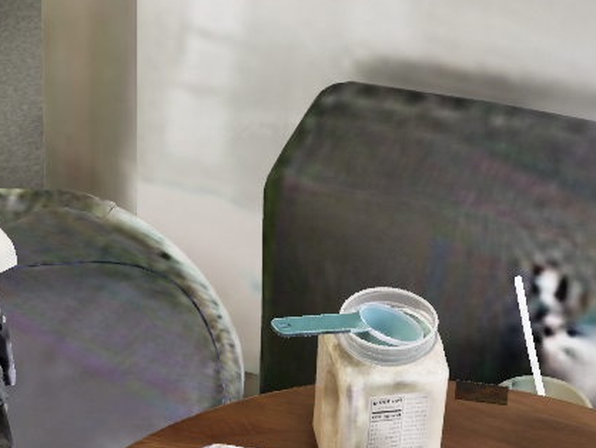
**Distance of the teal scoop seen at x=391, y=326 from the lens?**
Looks like 2.24 m.

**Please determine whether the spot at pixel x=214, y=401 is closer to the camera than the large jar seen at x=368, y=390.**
no

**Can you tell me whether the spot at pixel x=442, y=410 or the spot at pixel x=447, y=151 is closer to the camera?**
The spot at pixel x=442, y=410 is closest.

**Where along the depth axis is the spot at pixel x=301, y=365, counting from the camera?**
3.40 m.

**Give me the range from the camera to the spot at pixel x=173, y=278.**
Roughly 3.54 m from the viewpoint.

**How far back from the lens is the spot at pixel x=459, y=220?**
3.19 m, roughly.

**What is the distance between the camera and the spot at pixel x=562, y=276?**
Estimated at 3.20 m.

